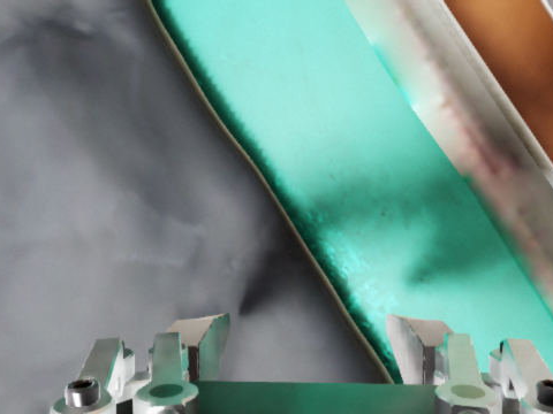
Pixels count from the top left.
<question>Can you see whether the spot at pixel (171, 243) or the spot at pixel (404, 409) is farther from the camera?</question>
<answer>The spot at pixel (171, 243)</answer>
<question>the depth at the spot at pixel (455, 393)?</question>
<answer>0.087 m</answer>
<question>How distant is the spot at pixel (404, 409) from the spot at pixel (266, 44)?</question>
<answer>0.175 m</answer>
